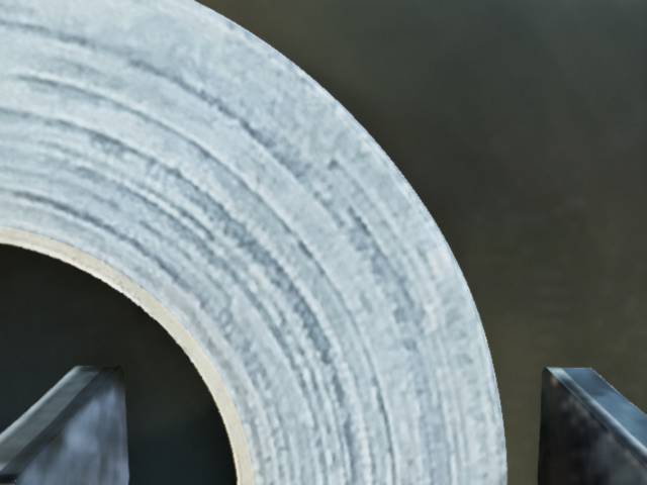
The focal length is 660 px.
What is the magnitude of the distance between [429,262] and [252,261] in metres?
0.02

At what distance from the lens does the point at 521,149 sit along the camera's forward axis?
13.6 cm

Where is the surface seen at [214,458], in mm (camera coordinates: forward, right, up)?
(145, -24, -48)

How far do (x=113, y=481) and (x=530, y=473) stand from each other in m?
0.09

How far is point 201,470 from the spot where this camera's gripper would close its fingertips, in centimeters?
4.8

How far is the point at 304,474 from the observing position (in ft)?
0.31

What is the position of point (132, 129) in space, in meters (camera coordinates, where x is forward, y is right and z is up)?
(0.088, -0.026, 0.015)

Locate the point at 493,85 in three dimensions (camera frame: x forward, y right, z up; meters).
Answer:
(0.134, 0.035, 0.032)

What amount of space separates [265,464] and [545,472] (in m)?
0.04

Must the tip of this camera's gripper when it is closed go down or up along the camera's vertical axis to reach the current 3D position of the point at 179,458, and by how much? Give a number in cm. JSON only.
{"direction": "down", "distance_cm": 1.9}

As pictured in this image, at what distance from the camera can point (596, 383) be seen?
0.10 metres

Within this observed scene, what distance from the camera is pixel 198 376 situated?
0.14 meters

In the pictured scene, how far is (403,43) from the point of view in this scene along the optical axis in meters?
0.13

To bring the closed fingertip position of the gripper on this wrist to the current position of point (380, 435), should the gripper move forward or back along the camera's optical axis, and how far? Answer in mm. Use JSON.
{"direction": "back", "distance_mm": 20}

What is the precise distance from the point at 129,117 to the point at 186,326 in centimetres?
3.0

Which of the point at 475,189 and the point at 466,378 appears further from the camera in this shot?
the point at 475,189

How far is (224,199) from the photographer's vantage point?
0.09 metres

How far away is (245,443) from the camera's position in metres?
0.09

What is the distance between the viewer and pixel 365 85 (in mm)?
134

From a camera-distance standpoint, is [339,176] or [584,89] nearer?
[339,176]

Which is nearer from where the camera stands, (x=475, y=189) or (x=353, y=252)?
(x=353, y=252)

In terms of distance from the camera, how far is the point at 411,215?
0.09m

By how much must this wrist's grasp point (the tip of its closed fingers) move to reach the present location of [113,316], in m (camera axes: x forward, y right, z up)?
(0.027, -0.047, 0.013)

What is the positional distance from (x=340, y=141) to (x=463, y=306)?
2.8 cm
